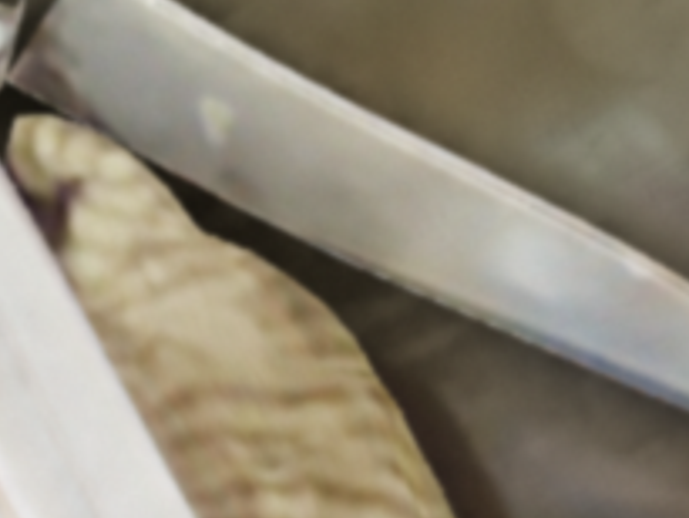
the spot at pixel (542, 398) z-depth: 21.7 inches
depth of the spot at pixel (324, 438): 20.5 inches
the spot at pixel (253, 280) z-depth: 20.5 inches
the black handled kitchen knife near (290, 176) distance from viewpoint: 21.3 inches
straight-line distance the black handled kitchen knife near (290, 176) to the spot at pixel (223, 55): 1.0 inches
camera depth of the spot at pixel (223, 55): 21.4 inches
